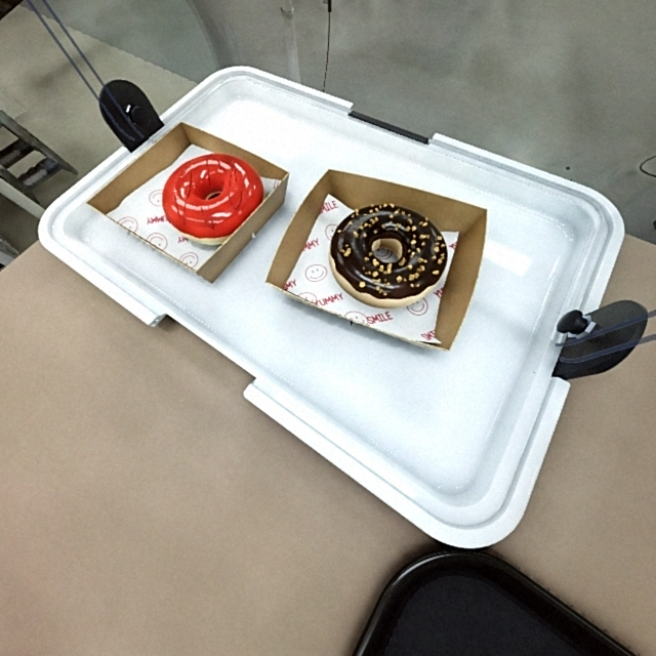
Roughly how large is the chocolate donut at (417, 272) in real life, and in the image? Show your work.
Actual size ≈ 9.1 cm
Edge pixels: (347, 215), (426, 295)
Size in the image = √((426 − 347)² + (295 − 215)²) = 112 px
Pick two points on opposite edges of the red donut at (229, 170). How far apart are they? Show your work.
Actual size ≈ 8.8 cm
Edge pixels: (176, 229), (244, 160)
Size in the image = √((244 − 176)² + (229 − 160)²) = 97 px
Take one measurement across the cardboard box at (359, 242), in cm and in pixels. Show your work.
Actual size ≈ 15.6 cm
Edge pixels: (292, 217), (475, 285)
Size in the image = √((475 − 292)² + (285 − 217)²) = 195 px
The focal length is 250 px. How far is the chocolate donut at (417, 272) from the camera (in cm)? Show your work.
Depth = focal length × actual size / size in the image = 250 × 9.1 / 112 = 20.3 cm
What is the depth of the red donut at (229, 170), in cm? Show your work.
Depth = focal length × actual size / size in the image = 250 × 8.8 / 97 = 22.7 cm
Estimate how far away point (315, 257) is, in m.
0.225
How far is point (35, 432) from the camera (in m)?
0.201
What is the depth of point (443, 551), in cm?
15.1
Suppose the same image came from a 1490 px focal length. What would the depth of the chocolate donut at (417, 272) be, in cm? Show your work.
Depth = focal length × actual size / size in the image = 1490 × 9.1 / 112 = 121.1 cm
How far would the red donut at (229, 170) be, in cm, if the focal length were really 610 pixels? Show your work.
Depth = focal length × actual size / size in the image = 610 × 8.8 / 97 = 55.3 cm
